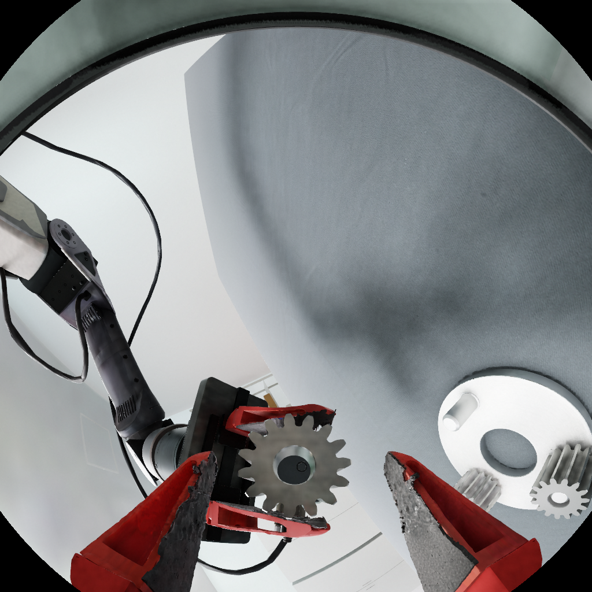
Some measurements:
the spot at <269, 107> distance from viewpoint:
23.1 cm
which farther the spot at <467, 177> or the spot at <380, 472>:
the spot at <380, 472>
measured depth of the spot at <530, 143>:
6.0 cm
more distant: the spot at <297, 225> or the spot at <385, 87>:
the spot at <297, 225>
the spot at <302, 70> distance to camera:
16.0 cm
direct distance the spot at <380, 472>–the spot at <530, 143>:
44.2 cm
